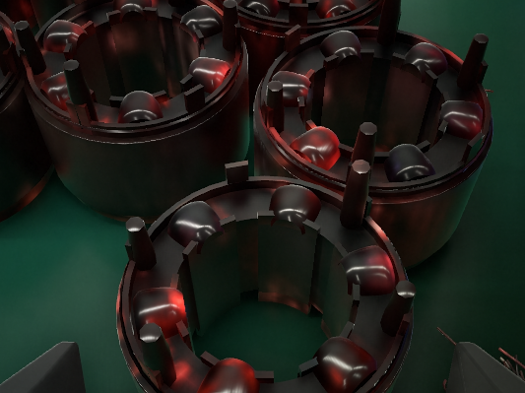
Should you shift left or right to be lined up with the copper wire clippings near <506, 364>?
Right

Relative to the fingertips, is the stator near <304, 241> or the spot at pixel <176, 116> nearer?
The stator near <304, 241>

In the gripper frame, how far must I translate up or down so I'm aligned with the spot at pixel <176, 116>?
Up by 34 millimetres

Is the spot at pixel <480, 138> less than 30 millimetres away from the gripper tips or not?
Nope

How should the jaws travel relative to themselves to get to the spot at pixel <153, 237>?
Left by 19 millimetres, up by 21 millimetres, forward by 9 millimetres

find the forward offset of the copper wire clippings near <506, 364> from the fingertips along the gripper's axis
Approximately 13 millimetres

